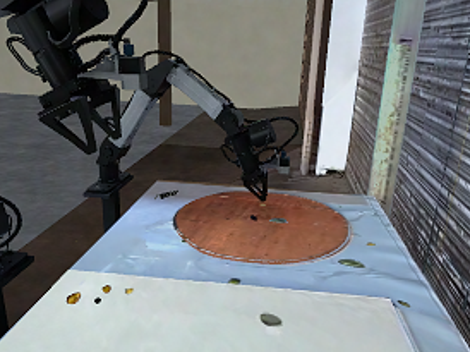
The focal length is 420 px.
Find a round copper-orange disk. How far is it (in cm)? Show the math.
Pixel: (294, 239)
Edges: (175, 222), (347, 233)
Span in the image = sqrt((347 - 175)^2 + (233 - 222)^2) = 172 px
Actual span: about 46.1 cm
Depth = focal length * actual span / span in the image = 420 * 46.1 / 172 = 112.6 cm
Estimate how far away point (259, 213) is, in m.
1.21
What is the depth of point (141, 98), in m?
1.23
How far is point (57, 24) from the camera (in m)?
0.56
